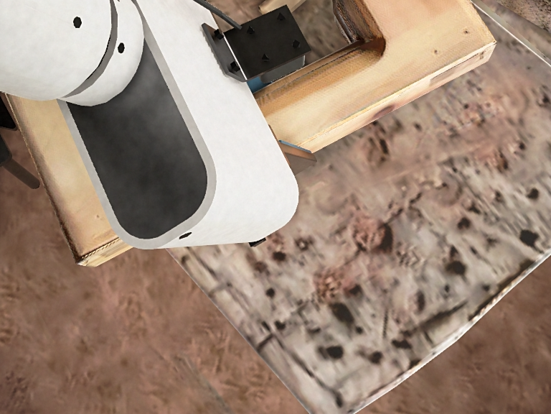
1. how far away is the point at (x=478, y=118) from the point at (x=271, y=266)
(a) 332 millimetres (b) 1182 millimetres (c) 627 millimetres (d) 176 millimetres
d
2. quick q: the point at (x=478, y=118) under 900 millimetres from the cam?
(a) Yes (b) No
a
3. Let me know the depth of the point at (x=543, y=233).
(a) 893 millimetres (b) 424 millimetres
b
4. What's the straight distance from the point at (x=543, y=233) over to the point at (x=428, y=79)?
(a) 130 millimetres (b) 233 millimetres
a
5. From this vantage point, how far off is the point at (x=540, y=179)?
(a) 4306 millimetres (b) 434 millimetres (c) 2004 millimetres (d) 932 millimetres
b
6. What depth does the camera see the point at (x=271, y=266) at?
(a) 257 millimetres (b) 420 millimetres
b
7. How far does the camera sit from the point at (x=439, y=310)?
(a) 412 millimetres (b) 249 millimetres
a
